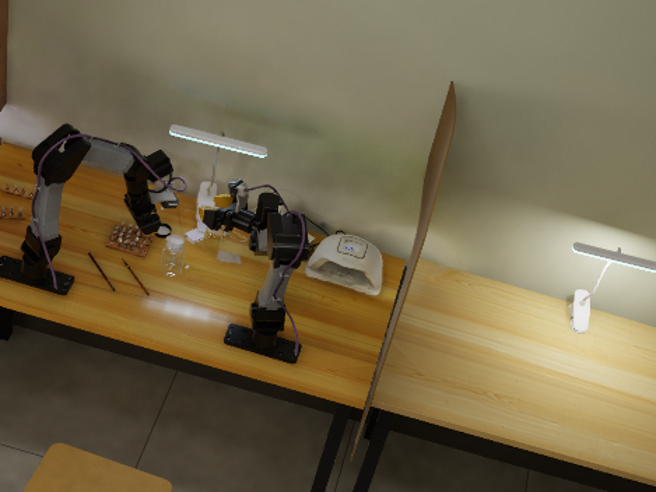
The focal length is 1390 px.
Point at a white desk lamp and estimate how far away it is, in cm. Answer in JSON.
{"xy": [204, 196], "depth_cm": 395.7}
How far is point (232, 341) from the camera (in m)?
3.642
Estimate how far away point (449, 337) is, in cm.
387.7
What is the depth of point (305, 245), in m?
3.389
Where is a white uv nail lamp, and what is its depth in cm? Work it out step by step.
Position in the image: (333, 253)
Edges: (314, 251), (381, 271)
Size in the image = √((381 - 314)² + (271 - 251)²) = 70 px
Real size ≈ 19.5 cm
Distance from the camera = focal length · real size / size in the image = 1390 · 19.5 / 70 = 387.2 cm
